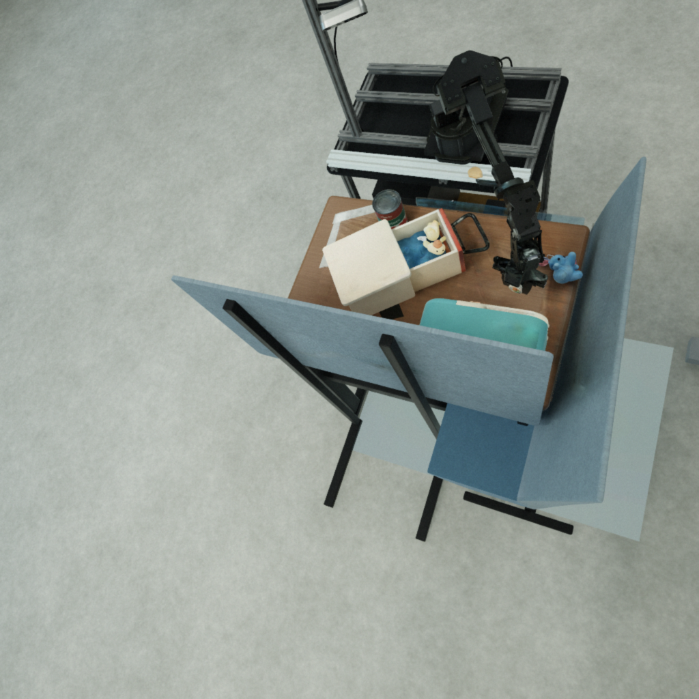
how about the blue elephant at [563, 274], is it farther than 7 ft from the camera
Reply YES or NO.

NO.

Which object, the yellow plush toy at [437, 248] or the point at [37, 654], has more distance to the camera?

The point at [37, 654] is further away.

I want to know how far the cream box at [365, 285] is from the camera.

About 3.4 ft.

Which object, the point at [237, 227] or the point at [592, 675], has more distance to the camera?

Looks like the point at [237, 227].

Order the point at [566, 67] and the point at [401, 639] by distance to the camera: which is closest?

That's the point at [401, 639].

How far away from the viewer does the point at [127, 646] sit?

5.5 ft.

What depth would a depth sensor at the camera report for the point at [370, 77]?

Close to 4.6 ft.

